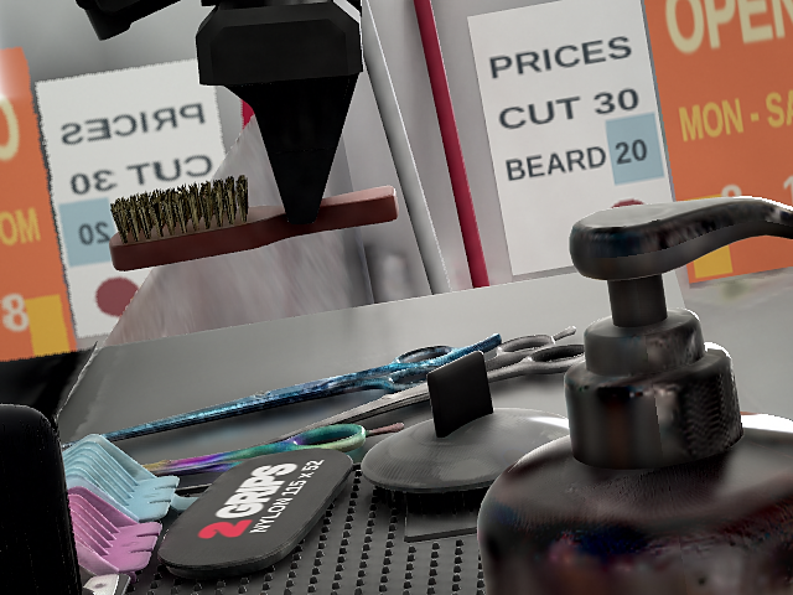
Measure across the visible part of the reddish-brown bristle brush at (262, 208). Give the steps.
Physical size ≈ 11.8 cm
Opposite edges: (114, 235), (392, 186)
Size in the image = √((392 − 114)² + (235 − 186)²) = 282 px
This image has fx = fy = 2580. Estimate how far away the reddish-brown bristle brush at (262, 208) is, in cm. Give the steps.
Depth = focal length × physical size / size in the image = 2580 × 11.8 / 282 = 108.0 cm
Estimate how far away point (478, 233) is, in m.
2.642
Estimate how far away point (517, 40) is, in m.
2.680
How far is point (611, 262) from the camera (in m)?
0.464
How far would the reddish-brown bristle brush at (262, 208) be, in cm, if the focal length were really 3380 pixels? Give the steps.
Depth = focal length × physical size / size in the image = 3380 × 11.8 / 282 = 141.4 cm
